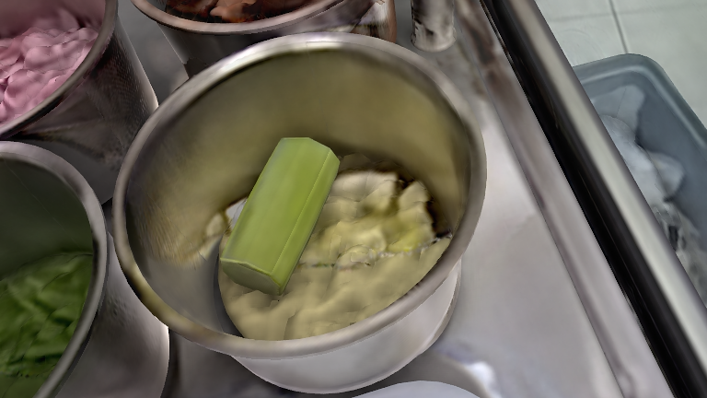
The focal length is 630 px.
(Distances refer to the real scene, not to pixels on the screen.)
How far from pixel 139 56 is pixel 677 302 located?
1.052ft

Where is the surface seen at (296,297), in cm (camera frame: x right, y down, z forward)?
(-2.3, 4.0, 25.8)

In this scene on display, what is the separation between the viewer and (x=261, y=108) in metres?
0.269

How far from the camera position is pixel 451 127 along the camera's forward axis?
22.6cm

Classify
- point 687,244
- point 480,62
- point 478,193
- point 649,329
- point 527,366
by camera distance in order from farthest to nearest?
point 687,244, point 480,62, point 649,329, point 527,366, point 478,193

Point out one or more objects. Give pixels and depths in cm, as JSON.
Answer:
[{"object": "steel container", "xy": [236, 125], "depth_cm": 26.8}]

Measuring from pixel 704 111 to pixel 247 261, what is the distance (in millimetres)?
1348

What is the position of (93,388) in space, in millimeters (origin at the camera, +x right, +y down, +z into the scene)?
(-87, 63, 211)

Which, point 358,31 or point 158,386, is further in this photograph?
point 358,31

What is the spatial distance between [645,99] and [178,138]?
0.637m

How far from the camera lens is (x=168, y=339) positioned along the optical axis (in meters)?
0.272

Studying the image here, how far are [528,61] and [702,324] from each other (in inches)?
6.43

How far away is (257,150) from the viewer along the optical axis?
284 mm

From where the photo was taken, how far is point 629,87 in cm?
74.1

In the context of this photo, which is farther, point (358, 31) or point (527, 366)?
point (358, 31)

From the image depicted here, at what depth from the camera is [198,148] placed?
0.258 m

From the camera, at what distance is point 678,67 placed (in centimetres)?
139.6

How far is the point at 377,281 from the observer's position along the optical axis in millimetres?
257
